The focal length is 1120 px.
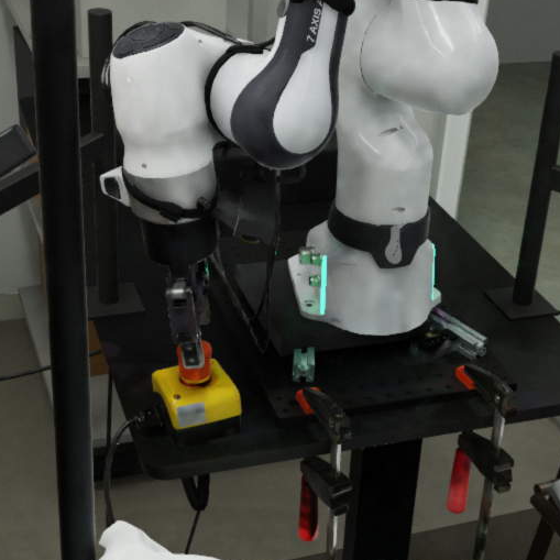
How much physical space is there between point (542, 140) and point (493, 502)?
1.281m

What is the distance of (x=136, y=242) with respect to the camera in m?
1.644

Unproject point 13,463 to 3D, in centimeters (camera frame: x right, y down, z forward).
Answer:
(-59.2, 41.0, 251.8)

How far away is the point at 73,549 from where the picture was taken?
0.881m

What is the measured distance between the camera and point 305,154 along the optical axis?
1.032 metres

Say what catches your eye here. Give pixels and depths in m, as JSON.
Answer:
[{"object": "yellow emergency stop box", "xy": [202, 408], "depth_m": 1.204}, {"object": "black stand", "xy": [58, 111], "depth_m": 0.712}]

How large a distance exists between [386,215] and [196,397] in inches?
11.88

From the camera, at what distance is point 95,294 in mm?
1491

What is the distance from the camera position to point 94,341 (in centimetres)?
262.3

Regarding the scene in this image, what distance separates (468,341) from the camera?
1.368 metres

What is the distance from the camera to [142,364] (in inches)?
53.39

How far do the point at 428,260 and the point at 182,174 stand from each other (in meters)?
0.409

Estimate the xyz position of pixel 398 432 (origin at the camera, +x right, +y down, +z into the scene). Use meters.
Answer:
(0.135, 0.173, 1.261)

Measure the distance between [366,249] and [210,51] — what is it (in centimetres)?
33.8

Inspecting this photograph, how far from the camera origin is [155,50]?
1.020 m
